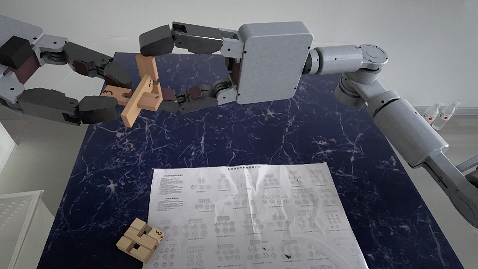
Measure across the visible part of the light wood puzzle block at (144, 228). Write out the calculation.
Physical span ≈ 6.7 cm
Opposite edges: (132, 222), (162, 238)
Span in pixels = √((162 - 132)² + (238 - 222)²) = 34 px
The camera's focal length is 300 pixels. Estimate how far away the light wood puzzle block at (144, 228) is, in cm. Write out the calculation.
Distance from the camera = focal length · physical span / span in pixels = 300 · 6.7 / 34 = 59.1 cm
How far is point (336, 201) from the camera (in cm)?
66.7
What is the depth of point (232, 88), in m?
0.552
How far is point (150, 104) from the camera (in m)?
0.450
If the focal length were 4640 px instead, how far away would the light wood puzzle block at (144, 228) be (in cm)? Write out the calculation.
Distance from the camera = focal length · physical span / span in pixels = 4640 · 6.7 / 34 = 914.4 cm
